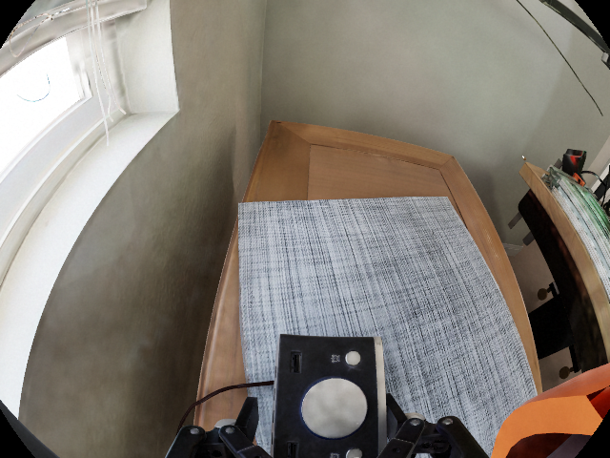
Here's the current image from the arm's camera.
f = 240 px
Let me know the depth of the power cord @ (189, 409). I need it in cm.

Around 14.5 centimetres

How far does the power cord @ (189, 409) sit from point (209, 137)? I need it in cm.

Around 34.7 centimetres

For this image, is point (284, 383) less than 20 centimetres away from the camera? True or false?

True

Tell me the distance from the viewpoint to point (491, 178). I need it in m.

Around 0.789 metres

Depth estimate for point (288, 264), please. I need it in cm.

Around 25.0 centimetres

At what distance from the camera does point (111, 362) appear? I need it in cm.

Around 14.0 centimetres

